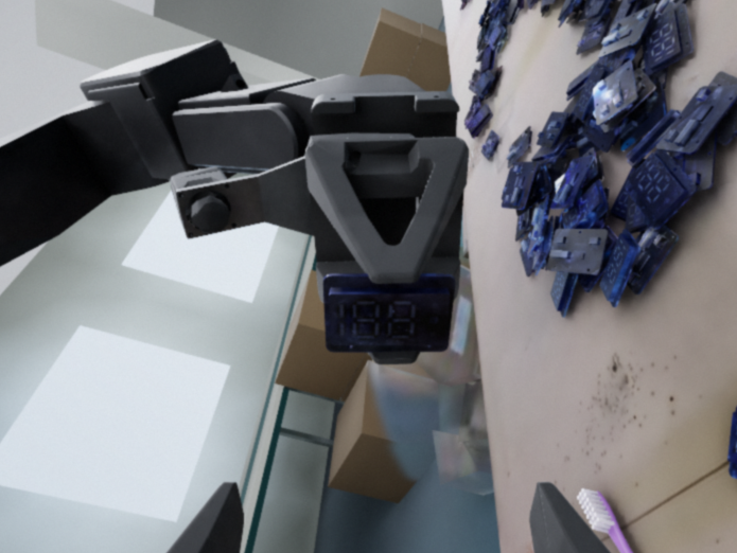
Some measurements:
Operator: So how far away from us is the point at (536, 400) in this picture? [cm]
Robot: 41.6
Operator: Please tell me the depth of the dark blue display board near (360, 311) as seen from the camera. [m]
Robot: 0.178
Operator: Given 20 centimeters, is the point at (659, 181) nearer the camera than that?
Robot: no
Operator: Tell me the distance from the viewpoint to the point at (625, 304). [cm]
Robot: 34.6
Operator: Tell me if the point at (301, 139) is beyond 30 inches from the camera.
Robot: no
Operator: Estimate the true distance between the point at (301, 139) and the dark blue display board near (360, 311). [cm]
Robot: 18.5
